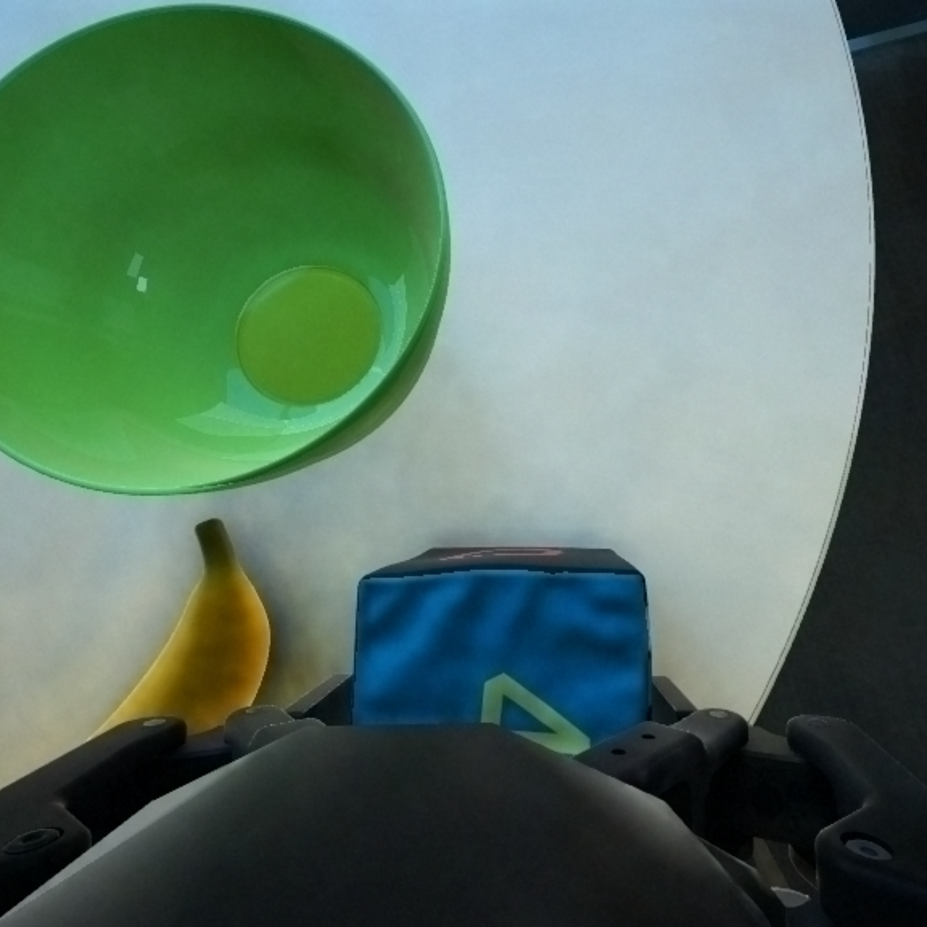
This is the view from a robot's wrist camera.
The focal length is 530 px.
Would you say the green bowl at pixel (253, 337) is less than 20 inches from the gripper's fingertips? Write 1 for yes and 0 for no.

1

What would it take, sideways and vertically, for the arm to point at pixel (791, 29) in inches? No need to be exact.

5 inches right, 12 inches up

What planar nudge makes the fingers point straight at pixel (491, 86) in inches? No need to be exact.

0 inches left, 10 inches up

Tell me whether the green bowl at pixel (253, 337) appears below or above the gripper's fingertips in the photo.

Above

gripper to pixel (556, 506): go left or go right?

Right

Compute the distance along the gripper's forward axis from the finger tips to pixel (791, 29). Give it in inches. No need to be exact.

About 2 inches

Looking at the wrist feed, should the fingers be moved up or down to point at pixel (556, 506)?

Up

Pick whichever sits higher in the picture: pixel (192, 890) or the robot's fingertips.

The robot's fingertips

